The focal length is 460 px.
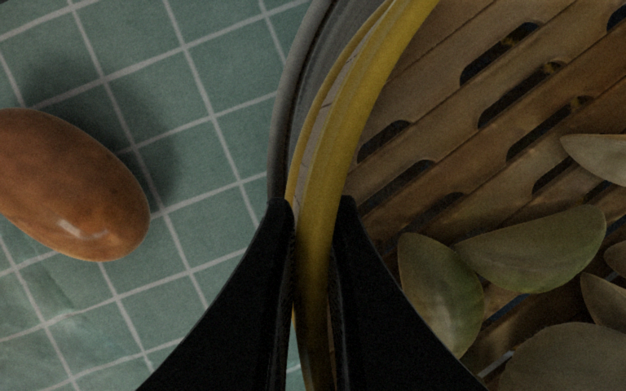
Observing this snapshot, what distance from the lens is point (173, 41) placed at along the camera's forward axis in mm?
249

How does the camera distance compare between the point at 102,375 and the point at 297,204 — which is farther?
the point at 102,375

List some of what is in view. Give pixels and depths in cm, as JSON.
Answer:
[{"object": "orange brown oval food", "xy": [55, 204], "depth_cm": 20.8}, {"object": "crescent dumpling", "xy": [594, 158], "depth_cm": 13.3}, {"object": "green dumpling", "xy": [557, 237], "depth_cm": 13.0}]

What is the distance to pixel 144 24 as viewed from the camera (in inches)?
9.73

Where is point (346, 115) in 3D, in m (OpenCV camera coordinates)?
(0.007, -0.017, 0.098)

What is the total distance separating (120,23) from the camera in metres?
0.247

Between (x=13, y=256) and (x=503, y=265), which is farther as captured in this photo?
(x=13, y=256)

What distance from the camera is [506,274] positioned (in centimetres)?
12.8

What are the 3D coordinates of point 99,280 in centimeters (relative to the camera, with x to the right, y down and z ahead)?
(-12.6, 5.0, 27.3)

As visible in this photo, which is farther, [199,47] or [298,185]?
[199,47]

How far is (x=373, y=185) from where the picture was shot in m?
0.140

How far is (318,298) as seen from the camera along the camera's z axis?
0.101m

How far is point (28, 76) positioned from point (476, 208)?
0.242 m

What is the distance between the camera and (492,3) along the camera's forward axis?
0.136 meters

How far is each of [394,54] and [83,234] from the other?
17.6cm

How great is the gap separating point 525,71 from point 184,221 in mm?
195

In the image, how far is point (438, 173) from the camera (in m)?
0.141

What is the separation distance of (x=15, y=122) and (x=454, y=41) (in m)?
0.195
